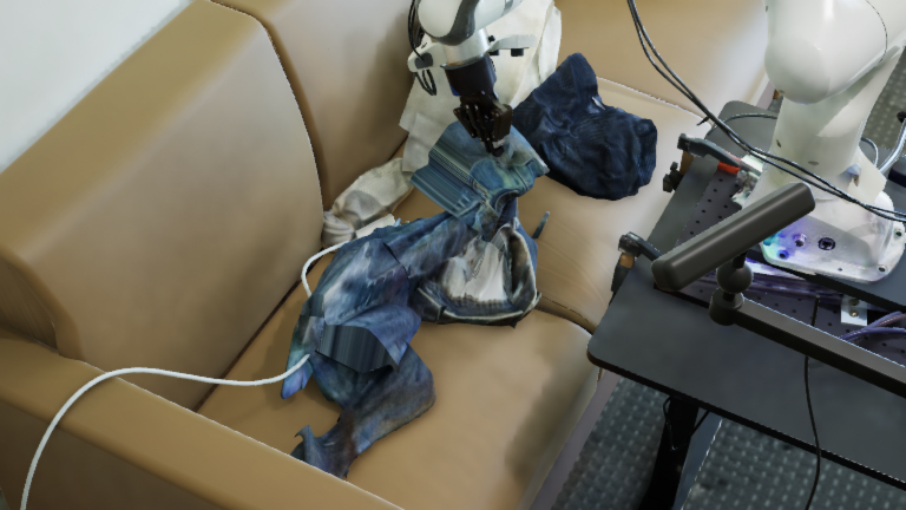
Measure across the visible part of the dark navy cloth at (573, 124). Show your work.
Actual size: about 26.0 cm
Edges: (535, 88), (640, 187)
Size in pixels = sqrt((640 - 535)^2 + (187 - 88)^2) = 144 px
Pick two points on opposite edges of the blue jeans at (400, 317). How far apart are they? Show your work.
Actual size: about 59.5 cm
Edges: (294, 437), (541, 160)
Size in pixels = sqrt((541 - 294)^2 + (437 - 160)^2) = 371 px
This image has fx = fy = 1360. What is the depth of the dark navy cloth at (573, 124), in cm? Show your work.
Distance = focal length * actual size / size in pixels = 1360 * 26.0 / 144 = 245.6 cm
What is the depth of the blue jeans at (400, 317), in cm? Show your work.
Distance = focal length * actual size / size in pixels = 1360 * 59.5 / 371 = 218.1 cm
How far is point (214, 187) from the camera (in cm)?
204.3
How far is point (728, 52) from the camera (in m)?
2.74
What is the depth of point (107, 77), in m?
2.02
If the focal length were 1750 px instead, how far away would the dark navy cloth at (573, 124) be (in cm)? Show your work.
Distance = focal length * actual size / size in pixels = 1750 * 26.0 / 144 = 316.0 cm
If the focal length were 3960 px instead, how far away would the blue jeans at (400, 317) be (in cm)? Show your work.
Distance = focal length * actual size / size in pixels = 3960 * 59.5 / 371 = 635.1 cm
